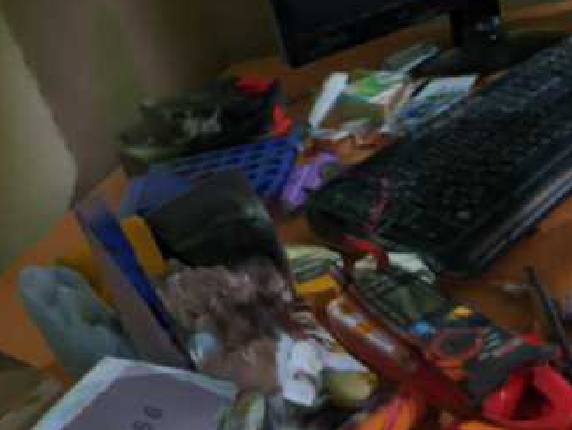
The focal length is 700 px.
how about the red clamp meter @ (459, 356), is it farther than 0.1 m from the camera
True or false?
true
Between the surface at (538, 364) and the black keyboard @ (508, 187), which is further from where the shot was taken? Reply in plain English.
The black keyboard @ (508, 187) sits farther back.
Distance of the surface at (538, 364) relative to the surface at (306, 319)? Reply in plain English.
Straight line: 0.148 m.
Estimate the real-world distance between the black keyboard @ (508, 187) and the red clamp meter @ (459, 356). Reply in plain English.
Roughly 0.202 m in a straight line.
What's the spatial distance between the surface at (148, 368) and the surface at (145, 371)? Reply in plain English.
roughly 0.002 m
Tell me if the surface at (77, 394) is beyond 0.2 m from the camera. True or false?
true
